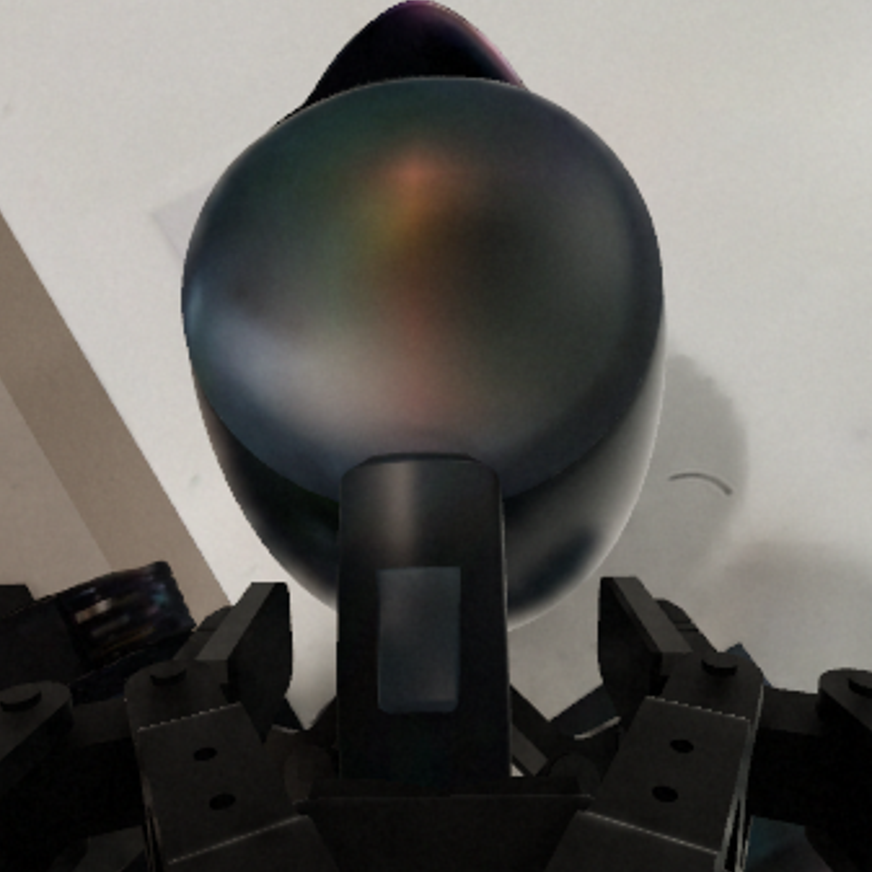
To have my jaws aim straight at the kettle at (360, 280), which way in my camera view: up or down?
up
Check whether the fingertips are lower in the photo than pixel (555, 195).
yes
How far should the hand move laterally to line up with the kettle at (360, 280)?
left by 1.8cm
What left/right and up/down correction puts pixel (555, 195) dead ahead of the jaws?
right by 2.5cm and up by 8.9cm
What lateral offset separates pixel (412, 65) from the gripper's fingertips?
left by 0.9cm
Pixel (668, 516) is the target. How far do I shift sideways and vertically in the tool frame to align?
right by 13.0cm and down by 5.2cm
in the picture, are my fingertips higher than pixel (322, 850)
yes
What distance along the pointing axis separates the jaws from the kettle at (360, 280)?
2.3cm
